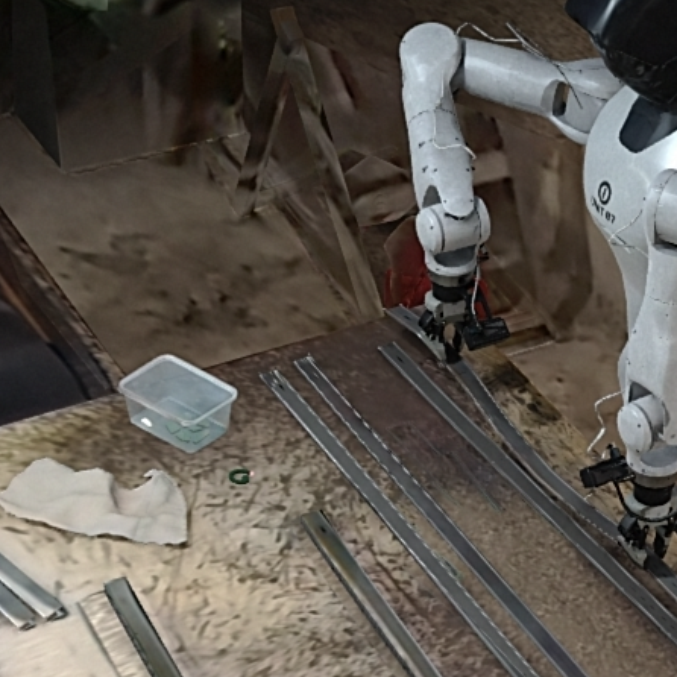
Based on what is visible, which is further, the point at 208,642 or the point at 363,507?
the point at 363,507

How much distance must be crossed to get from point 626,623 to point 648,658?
8.2 centimetres

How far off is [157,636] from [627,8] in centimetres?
113.9

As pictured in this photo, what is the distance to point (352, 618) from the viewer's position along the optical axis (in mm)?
4001

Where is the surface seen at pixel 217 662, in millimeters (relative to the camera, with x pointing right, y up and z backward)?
(-176, -473, -3922)

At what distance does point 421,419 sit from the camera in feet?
14.443

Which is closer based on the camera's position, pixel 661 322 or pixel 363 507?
pixel 661 322

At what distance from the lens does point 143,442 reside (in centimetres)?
435.8

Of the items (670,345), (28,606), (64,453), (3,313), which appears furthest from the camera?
(3,313)

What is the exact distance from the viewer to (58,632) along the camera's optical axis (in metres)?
3.977

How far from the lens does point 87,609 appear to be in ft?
13.187

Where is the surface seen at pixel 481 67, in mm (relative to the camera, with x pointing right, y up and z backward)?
(232, 437, -4351)

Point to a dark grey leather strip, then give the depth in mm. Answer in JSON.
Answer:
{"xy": [484, 403], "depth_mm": 4308}

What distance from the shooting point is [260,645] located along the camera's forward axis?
3952 millimetres

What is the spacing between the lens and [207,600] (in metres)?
4.036

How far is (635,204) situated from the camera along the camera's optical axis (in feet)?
13.307

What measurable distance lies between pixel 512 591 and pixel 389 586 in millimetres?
186

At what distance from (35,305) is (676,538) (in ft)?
4.095
